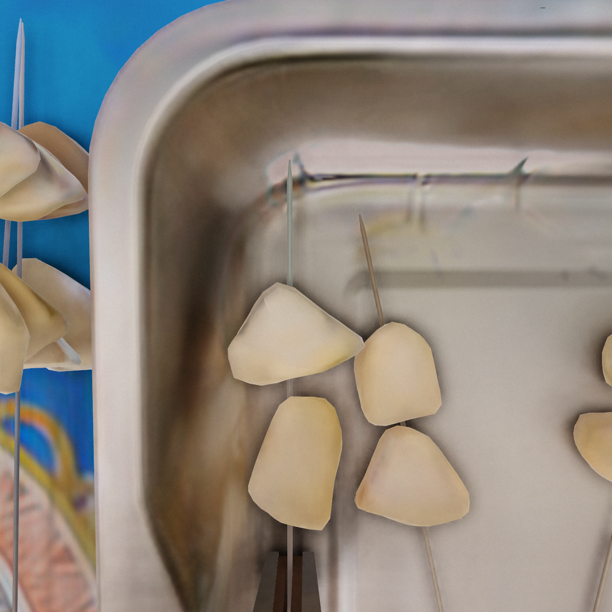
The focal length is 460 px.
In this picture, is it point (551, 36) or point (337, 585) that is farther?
point (337, 585)

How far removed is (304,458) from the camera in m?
0.133

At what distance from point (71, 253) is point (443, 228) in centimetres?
12.6

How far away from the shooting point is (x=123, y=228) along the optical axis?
0.332 ft

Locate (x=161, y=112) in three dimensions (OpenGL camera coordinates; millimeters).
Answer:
(-32, 42, -100)

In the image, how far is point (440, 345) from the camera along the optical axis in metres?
0.151

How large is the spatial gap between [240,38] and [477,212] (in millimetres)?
92

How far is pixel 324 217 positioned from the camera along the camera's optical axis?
15.2cm

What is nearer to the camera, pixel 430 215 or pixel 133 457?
pixel 133 457

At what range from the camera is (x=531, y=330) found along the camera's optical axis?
15.1cm

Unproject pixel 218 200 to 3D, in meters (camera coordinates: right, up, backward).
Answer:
(-0.025, 0.030, -0.130)

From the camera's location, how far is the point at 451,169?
14.7 centimetres

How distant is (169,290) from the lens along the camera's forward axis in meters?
0.112

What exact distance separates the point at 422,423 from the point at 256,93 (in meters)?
0.112

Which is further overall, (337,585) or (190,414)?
(337,585)

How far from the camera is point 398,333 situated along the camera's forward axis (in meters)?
0.137

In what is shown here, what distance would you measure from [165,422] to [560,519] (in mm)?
133
